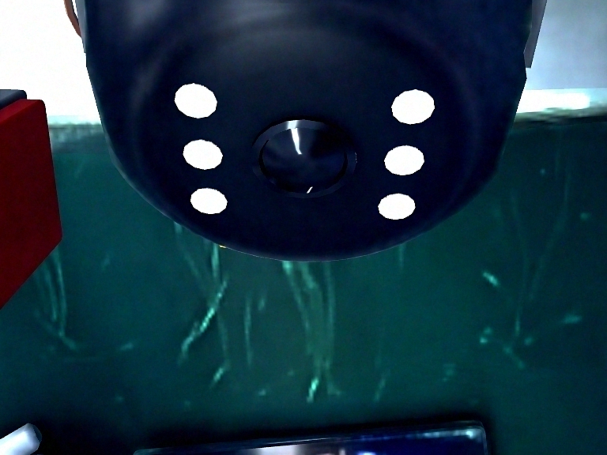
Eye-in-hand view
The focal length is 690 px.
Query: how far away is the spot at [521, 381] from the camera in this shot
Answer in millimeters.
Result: approx. 310 millimeters
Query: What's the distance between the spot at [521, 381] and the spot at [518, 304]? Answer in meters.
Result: approx. 0.036 meters
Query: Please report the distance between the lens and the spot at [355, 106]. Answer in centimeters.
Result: approx. 10.8 centimeters
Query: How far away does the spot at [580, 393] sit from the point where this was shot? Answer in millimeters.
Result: approx. 309 millimeters
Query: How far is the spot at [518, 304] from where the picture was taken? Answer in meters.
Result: approx. 0.303 meters
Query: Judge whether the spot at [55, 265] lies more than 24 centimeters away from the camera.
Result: yes
